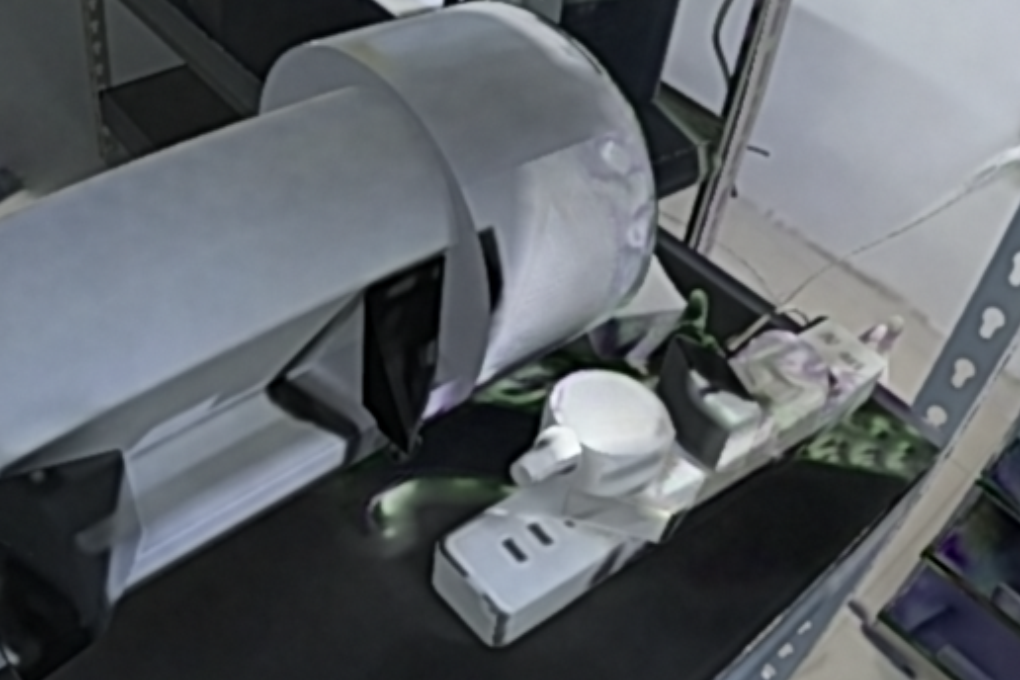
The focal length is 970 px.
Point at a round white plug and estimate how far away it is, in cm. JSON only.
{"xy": [605, 433], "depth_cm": 38.7}
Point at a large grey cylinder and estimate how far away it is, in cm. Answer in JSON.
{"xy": [18, 348], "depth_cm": 27.2}
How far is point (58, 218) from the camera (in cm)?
29.4
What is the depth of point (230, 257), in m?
0.318
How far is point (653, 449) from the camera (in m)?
0.390
